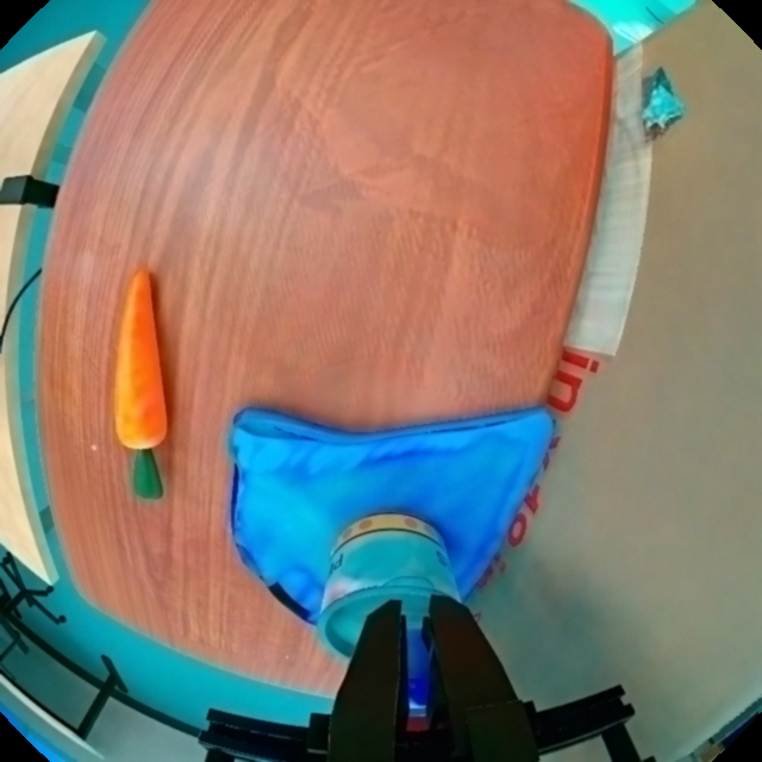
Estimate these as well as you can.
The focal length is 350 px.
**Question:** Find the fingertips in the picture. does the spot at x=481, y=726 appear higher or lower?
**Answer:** In the picture, the spot at x=481, y=726 appears lower than the fingertips.

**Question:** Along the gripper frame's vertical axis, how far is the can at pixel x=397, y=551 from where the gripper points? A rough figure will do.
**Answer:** The gripper should go 1 centimetre down.

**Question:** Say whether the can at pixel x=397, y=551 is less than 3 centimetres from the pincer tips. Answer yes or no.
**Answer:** no

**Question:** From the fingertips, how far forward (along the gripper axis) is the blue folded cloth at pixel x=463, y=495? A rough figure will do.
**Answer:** About 8 centimetres, forward only.

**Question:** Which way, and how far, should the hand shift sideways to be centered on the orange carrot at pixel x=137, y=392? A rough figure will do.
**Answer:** From here, 13 centimetres to the left.

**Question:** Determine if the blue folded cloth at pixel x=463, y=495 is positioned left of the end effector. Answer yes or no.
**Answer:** no

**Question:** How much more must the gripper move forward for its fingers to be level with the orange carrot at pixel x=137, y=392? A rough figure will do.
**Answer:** Roughly 7 centimetres.

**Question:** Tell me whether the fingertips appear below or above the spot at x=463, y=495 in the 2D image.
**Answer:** The fingertips appear below the spot at x=463, y=495 in the 2D image.

